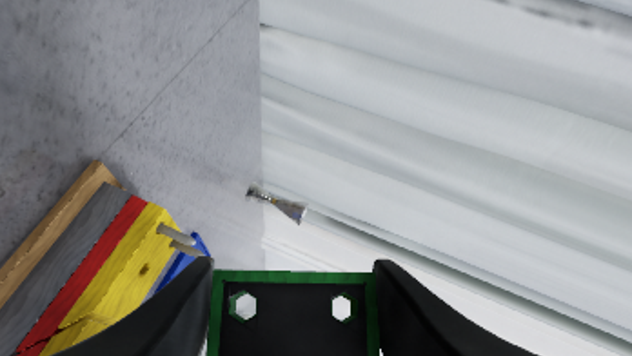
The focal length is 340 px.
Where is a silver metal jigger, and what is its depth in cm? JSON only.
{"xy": [287, 207], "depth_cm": 63.3}
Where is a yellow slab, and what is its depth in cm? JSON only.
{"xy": [111, 286], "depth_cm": 22.2}
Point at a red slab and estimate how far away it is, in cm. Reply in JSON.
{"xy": [133, 206], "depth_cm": 24.7}
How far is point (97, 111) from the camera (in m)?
0.235
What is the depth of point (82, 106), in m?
0.222
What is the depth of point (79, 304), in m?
0.215
